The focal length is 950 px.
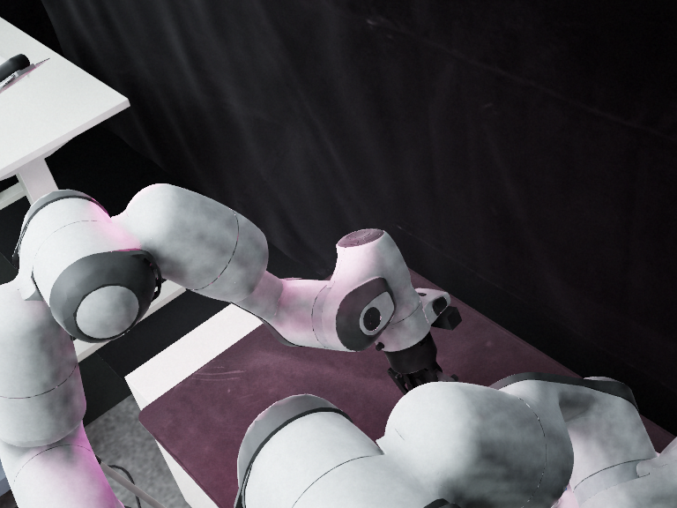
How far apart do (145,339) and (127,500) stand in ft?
1.972

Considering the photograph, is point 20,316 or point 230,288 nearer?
point 20,316

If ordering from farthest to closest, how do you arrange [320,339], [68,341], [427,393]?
[320,339]
[68,341]
[427,393]

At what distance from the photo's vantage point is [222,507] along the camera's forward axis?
61.78 inches

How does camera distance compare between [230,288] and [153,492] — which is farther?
[153,492]

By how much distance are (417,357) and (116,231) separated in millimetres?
525

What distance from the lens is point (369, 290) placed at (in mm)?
1289

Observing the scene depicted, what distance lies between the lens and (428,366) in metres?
1.402

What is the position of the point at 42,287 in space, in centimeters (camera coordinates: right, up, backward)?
(-32.0, -3.6, -102.6)

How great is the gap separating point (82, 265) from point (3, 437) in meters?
0.277

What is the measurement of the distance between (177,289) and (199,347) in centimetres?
93.2

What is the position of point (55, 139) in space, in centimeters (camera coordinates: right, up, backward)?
(-75.3, 30.3, -252.2)

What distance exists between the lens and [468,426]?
72.7 cm

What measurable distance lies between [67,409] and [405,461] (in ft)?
1.755

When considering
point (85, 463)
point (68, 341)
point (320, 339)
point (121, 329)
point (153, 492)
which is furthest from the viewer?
point (153, 492)

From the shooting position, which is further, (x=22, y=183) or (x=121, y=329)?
(x=22, y=183)

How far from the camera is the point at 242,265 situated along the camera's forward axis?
3.679 feet

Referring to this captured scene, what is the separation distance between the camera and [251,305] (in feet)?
4.252

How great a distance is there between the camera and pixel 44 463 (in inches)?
46.42

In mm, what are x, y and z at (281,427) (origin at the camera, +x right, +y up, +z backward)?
(-45, -138, -753)

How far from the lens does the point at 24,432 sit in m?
1.103

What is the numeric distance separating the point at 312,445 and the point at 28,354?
454mm

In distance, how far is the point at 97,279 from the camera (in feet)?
3.226
